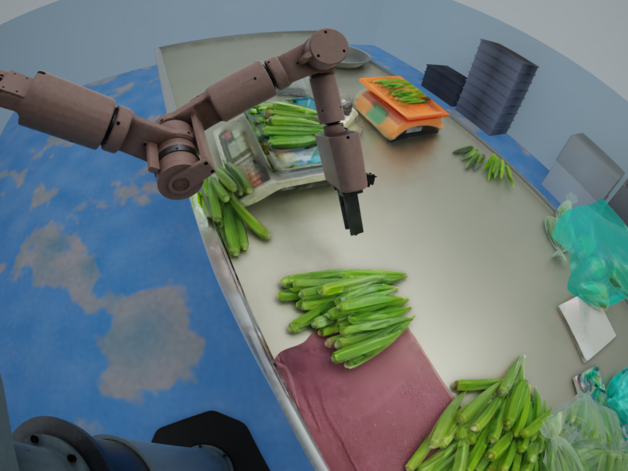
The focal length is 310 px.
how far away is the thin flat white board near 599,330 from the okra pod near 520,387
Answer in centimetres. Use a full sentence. The actual distance between the okra pod near 520,387 and the thin flat white board near 599,330 is close to 43.7cm.
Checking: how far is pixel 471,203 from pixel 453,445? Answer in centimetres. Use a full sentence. The segment joining pixel 471,203 and pixel 453,445 has a length of 69.0cm.
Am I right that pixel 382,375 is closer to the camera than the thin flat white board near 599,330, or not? Yes.
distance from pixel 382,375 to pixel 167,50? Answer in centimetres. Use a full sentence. Between pixel 382,375 and pixel 167,50, the distance is 193.4cm.
